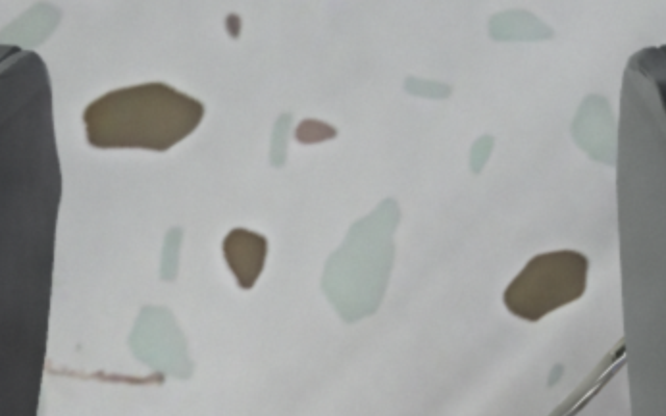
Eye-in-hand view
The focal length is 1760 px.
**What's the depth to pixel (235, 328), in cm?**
About 32.2 centimeters.

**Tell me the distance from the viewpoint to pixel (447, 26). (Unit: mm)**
Maybe 317 millimeters.

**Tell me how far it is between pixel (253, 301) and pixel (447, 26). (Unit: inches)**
Roughly 2.4 inches.

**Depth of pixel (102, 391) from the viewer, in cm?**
31.6 centimeters, roughly.

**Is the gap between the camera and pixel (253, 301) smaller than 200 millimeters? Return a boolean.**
False

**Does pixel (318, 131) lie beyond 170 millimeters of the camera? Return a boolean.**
True

